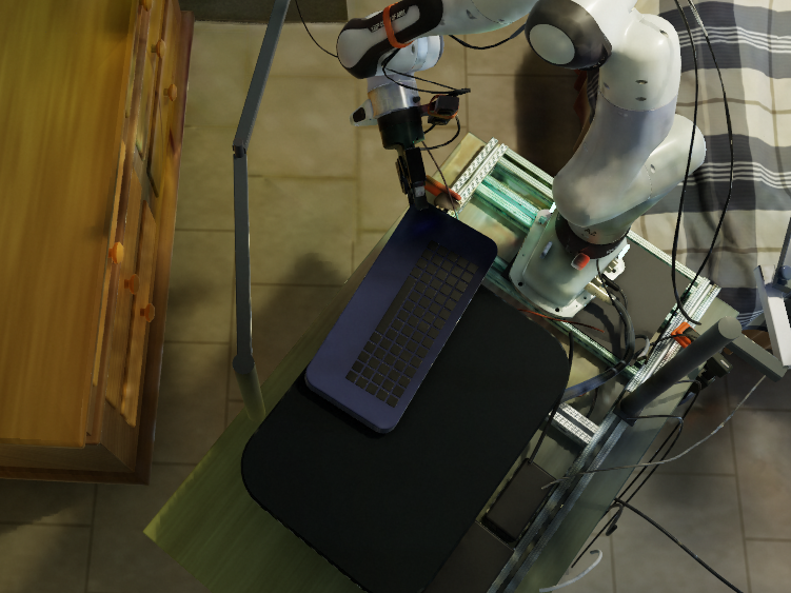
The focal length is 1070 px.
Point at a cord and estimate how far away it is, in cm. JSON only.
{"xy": [630, 333], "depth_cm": 186.7}
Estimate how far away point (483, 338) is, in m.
1.775
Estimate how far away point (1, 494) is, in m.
2.612
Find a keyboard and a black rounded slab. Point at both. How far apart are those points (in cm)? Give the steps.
Keyboard: pixel (440, 277), depth ≈ 179.0 cm
Black rounded slab: pixel (492, 362), depth ≈ 176.0 cm
Gap across the image ≈ 16.0 cm
Depth gap = 179.0 − 176.0 = 3.0 cm
Total distance = √(gap across the image² + depth gap²) = √(16.0² + 3.0²) = 16.3 cm
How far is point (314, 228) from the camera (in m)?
2.836
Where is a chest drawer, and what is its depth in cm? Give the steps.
Pixel: (140, 303)
Opposite edges: (130, 425), (153, 218)
Span in the image = √((153 − 130)² + (425 − 218)²) = 208 px
Real span ≈ 50.0 cm
Distance = focal length × real span / span in the image = 1070 × 50.0 / 208 = 257.2 cm
